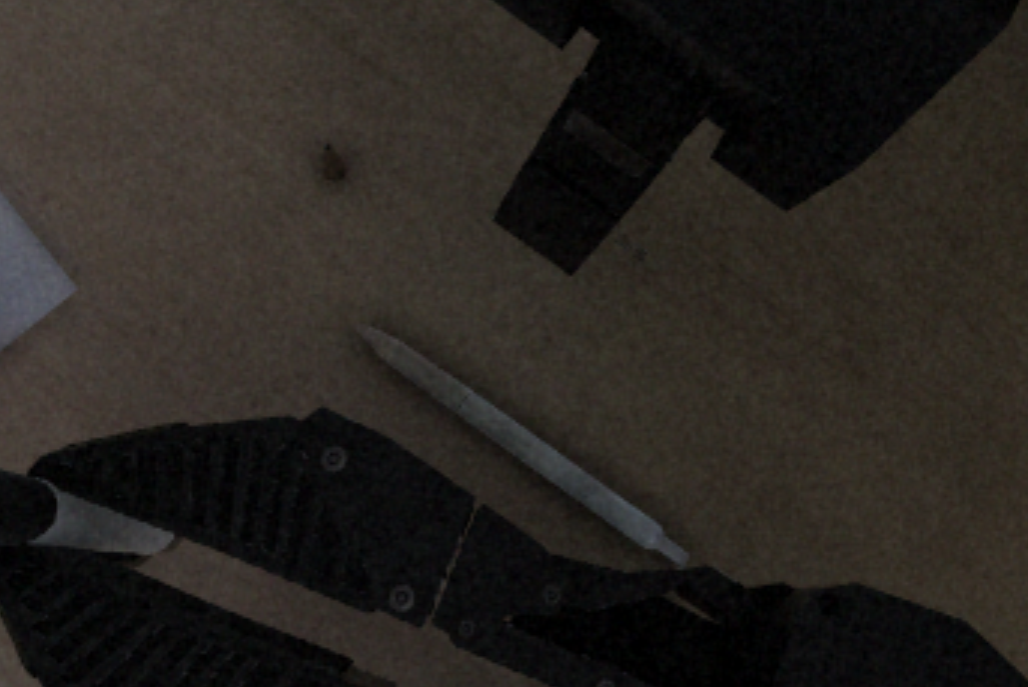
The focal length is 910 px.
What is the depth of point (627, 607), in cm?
17.7
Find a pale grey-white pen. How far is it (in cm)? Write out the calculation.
Pixel: (472, 412)
Edges: (353, 323), (686, 560)
Span in pixels = sqrt((686 - 353)^2 + (560 - 323)^2) = 409 px
Physical span: about 13.7 cm
Depth = focal length * physical span / span in pixels = 910 * 13.7 / 409 = 30.5 cm
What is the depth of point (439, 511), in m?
0.17
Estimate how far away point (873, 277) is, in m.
0.36
